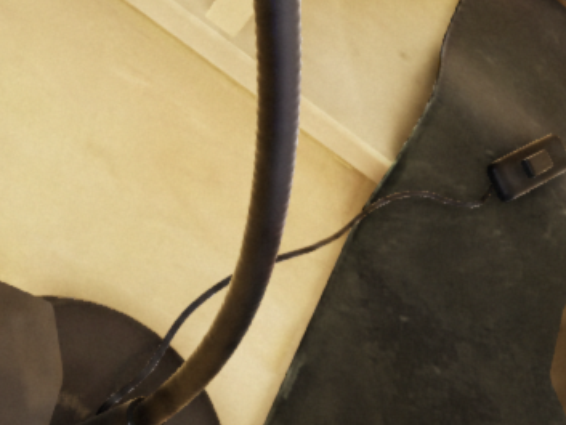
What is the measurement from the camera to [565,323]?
10.0 cm

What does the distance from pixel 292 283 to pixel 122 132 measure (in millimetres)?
97

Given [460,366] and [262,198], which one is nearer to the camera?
[262,198]

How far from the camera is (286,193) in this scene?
14.7cm

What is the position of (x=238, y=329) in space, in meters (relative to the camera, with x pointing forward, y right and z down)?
(0.170, -0.009, 0.024)

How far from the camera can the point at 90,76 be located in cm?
35.9

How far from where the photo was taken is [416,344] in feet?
1.252

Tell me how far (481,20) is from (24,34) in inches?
10.97

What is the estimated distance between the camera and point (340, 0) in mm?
448

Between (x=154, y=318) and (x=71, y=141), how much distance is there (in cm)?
8.0

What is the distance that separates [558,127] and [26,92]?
30.7cm

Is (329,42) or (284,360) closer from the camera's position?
(284,360)

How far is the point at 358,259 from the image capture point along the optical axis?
0.387m

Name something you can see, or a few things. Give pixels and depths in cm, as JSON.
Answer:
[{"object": "inline cord switch", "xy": [509, 185], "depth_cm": 41.9}]

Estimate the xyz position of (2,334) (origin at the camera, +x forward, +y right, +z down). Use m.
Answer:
(0.080, -0.027, 0.012)

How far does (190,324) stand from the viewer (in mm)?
329

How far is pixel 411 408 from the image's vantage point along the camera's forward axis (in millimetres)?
363

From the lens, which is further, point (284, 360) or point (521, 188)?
point (521, 188)
